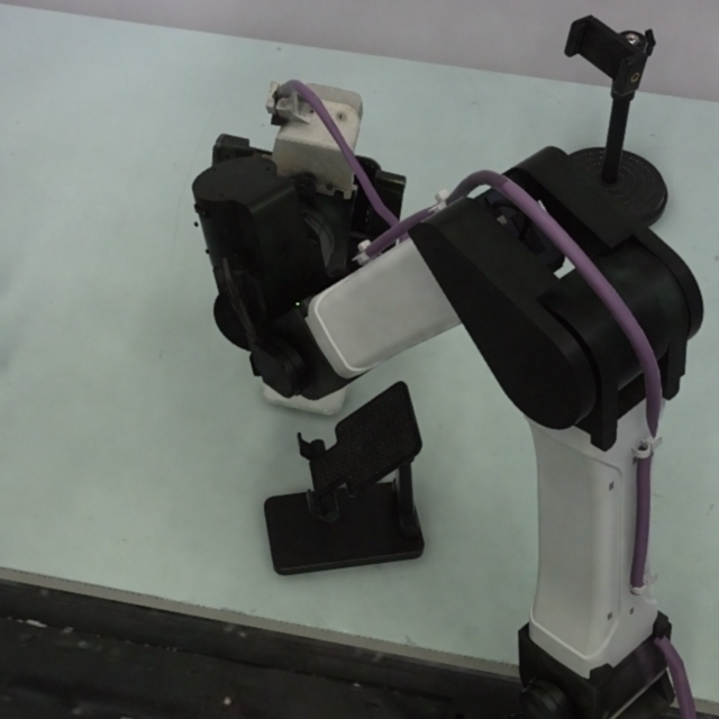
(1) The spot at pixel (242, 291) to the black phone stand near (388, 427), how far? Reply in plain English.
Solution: The distance from the spot at pixel (242, 291) to the black phone stand near (388, 427) is 0.167 m.
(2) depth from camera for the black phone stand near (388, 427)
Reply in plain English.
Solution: The black phone stand near (388, 427) appears at a camera distance of 1.067 m.
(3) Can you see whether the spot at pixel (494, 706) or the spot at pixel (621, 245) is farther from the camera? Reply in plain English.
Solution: For the spot at pixel (494, 706) versus the spot at pixel (621, 245), the deeper object is the spot at pixel (494, 706).
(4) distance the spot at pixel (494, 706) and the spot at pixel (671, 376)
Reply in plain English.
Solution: From the spot at pixel (494, 706) to the spot at pixel (671, 376) it is 0.346 m.
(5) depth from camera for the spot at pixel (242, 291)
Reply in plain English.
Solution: The camera sees the spot at pixel (242, 291) at a depth of 0.967 m.
